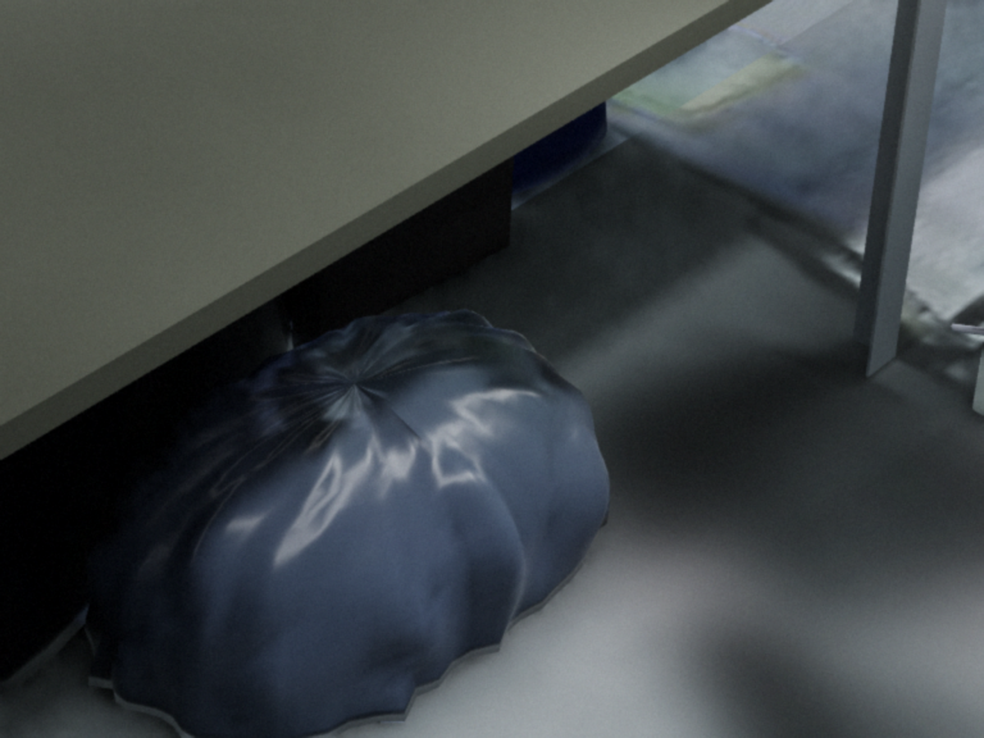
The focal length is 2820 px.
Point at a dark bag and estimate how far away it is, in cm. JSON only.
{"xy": [369, 568], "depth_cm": 173.7}
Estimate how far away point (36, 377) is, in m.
1.373
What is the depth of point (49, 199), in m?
1.506
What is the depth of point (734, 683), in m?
1.823
